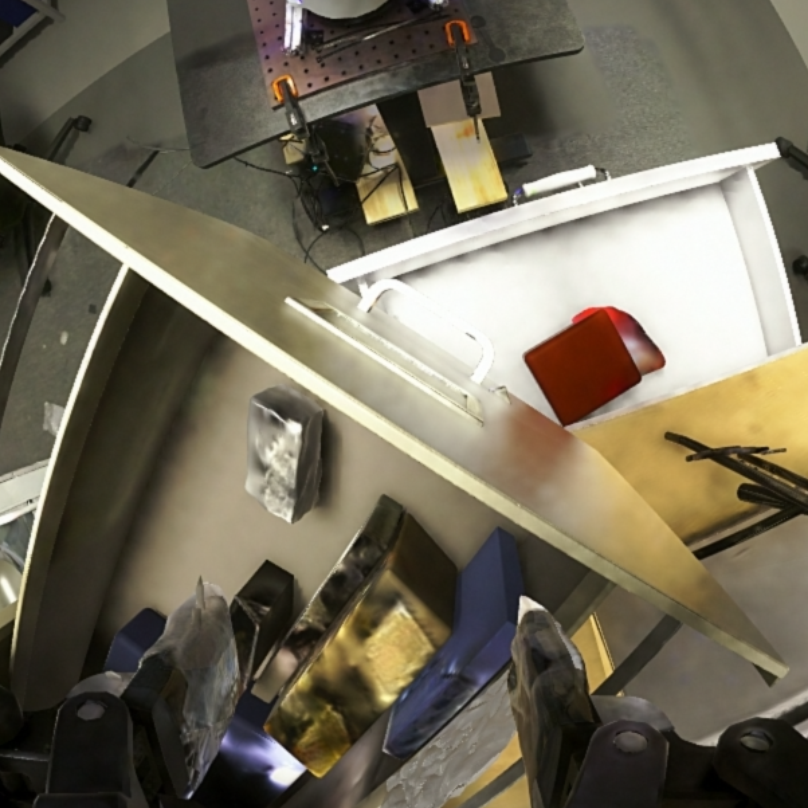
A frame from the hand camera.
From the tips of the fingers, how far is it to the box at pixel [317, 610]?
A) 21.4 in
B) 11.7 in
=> B)
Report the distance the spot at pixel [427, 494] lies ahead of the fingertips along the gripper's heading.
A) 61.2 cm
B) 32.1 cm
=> B)
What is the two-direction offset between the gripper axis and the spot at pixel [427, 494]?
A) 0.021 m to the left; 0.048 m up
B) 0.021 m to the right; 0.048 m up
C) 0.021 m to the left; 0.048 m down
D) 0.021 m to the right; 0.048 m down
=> D)
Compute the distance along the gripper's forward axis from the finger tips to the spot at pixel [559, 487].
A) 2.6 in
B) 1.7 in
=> A)
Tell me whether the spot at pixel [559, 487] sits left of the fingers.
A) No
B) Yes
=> A)
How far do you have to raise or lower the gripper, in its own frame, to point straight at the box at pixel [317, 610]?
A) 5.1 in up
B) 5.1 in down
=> B)
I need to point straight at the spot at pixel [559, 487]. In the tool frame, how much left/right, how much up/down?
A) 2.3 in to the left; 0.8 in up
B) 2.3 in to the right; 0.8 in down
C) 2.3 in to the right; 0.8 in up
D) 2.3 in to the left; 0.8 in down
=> C)
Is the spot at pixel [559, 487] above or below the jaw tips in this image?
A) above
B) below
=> A)
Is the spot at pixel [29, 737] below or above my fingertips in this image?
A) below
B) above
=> A)
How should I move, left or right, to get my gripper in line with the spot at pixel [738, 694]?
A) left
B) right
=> B)
